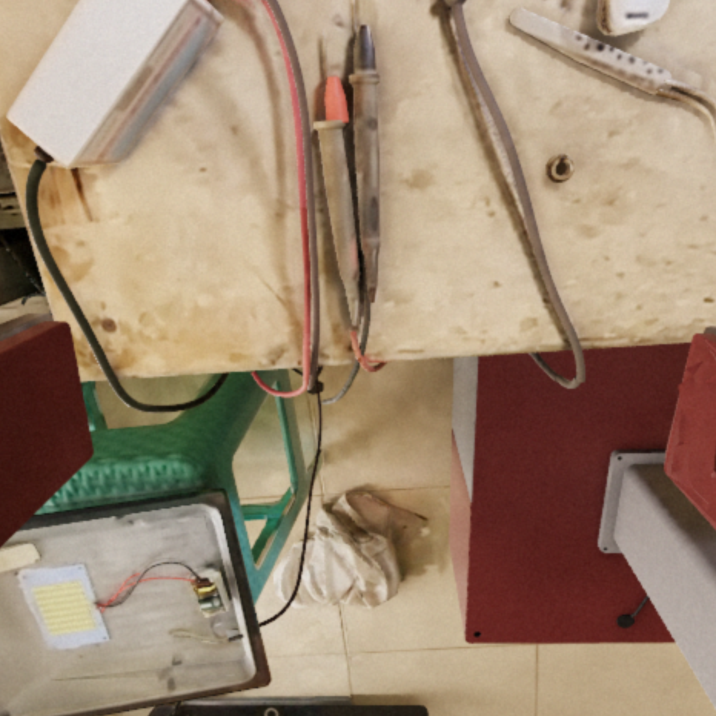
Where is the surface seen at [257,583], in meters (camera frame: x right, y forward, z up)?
(-0.141, 0.769, -0.316)

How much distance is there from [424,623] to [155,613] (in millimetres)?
828

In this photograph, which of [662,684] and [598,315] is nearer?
[598,315]

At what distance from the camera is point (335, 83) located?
0.28 meters

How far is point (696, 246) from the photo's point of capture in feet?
1.02

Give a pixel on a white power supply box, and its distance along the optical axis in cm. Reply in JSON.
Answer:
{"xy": [109, 96], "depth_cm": 24.4}

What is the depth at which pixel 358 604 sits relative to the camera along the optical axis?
1.25 m

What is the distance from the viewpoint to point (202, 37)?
0.28 m

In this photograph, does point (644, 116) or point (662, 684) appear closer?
point (644, 116)

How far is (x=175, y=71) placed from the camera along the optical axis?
27.9 centimetres

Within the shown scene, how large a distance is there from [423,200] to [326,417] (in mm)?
861

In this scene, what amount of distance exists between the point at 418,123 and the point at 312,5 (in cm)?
7.6

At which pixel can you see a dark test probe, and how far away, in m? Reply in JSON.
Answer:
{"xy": [364, 182], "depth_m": 0.297}

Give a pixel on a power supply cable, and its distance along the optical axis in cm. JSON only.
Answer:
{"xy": [57, 275], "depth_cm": 30.9}

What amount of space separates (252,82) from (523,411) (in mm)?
607

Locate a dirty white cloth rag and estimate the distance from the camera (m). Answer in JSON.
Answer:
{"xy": [355, 561], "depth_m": 1.208}

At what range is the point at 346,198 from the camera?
0.30m

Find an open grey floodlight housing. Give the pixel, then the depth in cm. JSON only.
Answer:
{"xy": [31, 633], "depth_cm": 66.8}

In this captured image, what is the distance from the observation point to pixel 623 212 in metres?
0.31

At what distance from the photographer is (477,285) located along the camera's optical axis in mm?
325

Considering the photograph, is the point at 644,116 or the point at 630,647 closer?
the point at 644,116

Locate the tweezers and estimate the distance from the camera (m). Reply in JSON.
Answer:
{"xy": [572, 43], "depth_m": 0.277}

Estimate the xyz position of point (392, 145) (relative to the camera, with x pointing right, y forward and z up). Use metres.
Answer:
(0.019, 0.301, 0.114)
